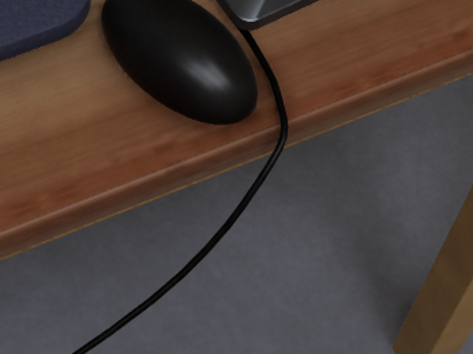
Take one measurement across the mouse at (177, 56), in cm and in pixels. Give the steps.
True size ≈ 5.8 cm
Endpoints: (148, 95), (212, 13)
Size in the image = √((212 − 148)² + (95 − 13)²) = 104 px
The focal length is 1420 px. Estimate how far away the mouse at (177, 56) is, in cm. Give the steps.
Depth = focal length × true size / size in the image = 1420 × 5.8 / 104 = 79.2 cm
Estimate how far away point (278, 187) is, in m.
1.638
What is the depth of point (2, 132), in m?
0.762
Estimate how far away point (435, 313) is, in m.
1.410
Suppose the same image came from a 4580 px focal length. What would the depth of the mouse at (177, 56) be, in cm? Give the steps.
Depth = focal length × true size / size in the image = 4580 × 5.8 / 104 = 255.4 cm
